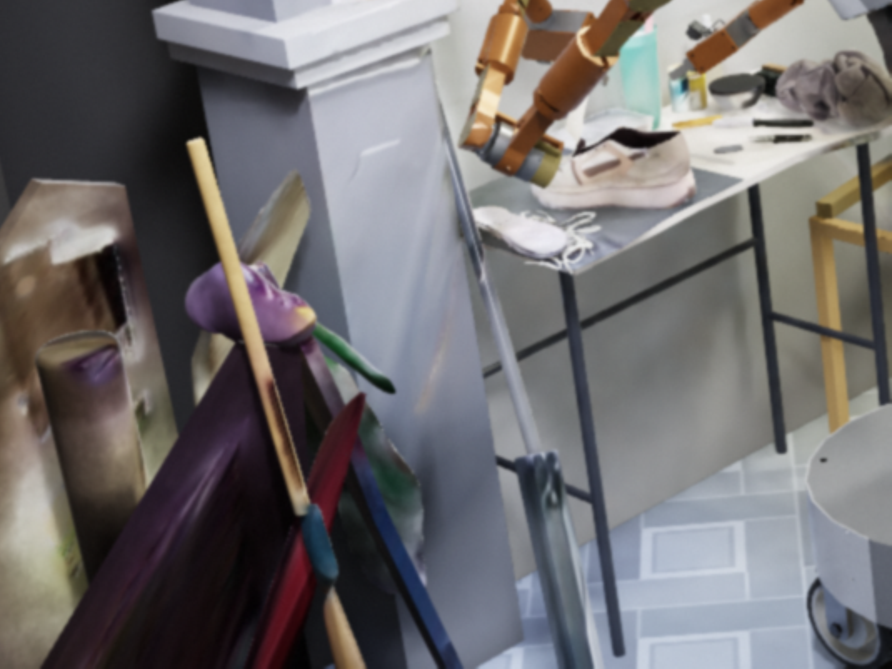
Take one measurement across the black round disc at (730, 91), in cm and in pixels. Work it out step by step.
Real size ≈ 8.6 cm
Edges: (710, 91), (761, 91)
Apparent size = 761 − 710 = 51 px
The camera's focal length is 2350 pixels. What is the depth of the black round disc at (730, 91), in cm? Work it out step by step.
Distance = focal length × real size ÷ apparent size = 2350 × 8.6 ÷ 51 = 396.3 cm
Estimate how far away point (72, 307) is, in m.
3.478
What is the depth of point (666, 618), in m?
3.948
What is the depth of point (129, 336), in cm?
355.0
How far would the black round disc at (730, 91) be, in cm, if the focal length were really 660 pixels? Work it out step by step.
Distance = focal length × real size ÷ apparent size = 660 × 8.6 ÷ 51 = 111.3 cm
